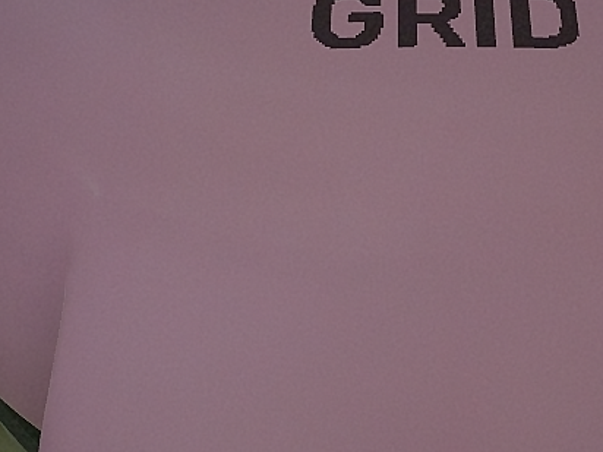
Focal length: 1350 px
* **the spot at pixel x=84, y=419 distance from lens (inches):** 4
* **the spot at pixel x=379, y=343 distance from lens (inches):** 4
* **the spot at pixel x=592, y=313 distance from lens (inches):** 4
